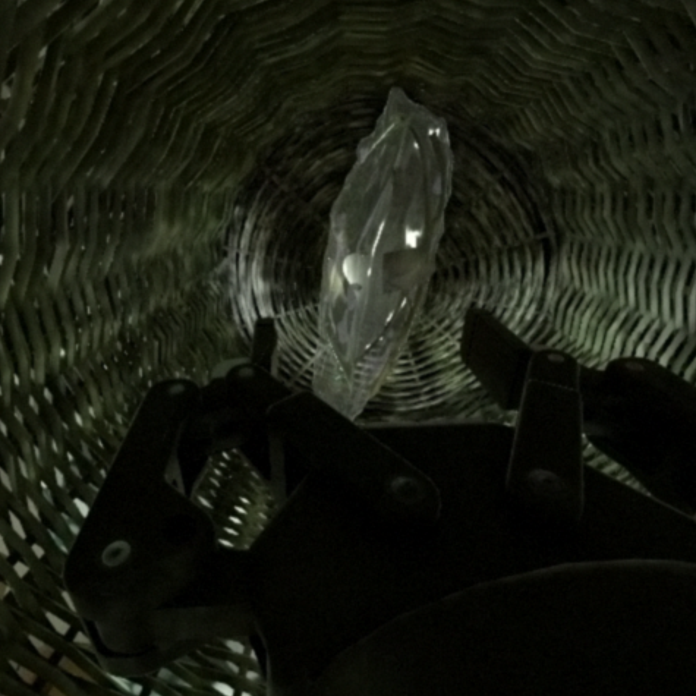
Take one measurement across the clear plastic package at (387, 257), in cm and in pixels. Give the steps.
True size ≈ 5.4 cm
Endpoints: (328, 244), (434, 267)
Size in the image = sqrt((434 - 328)^2 + (267 - 244)^2) = 108 px
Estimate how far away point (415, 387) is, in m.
0.26
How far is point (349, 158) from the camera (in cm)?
20.9
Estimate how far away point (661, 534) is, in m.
0.07
